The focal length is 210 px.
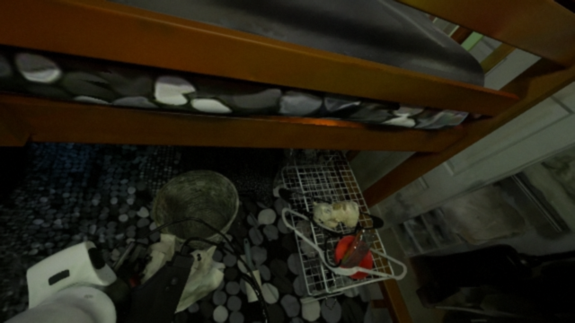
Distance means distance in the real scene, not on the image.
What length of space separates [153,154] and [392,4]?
44.40 inches

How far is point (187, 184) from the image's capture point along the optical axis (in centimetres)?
83.9

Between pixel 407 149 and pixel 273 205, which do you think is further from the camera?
pixel 273 205

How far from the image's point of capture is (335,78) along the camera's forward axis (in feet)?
1.150

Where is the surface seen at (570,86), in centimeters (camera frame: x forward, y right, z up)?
(93.5, 126.4, 33.6)

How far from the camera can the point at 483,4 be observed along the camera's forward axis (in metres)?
0.293

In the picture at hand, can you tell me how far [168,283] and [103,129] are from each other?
0.888 feet

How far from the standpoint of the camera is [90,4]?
0.212 metres

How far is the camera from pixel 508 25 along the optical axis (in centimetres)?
33.0

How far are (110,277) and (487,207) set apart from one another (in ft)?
6.539

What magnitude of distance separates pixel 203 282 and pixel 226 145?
1.244ft

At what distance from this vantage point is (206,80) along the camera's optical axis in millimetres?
313

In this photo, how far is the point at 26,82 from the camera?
25.9cm

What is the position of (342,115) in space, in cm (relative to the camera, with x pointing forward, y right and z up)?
(44.7, 11.8, 9.9)

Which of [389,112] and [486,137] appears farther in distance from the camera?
[486,137]

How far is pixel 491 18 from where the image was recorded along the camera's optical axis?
313mm

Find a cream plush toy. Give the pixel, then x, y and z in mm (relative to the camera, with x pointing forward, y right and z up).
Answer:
[331, 213], at (669, 140, -165)

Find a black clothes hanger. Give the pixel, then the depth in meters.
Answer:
(378,224), 0.774 meters

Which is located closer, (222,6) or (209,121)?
(222,6)

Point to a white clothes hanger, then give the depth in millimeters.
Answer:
(344, 271), 612 millimeters
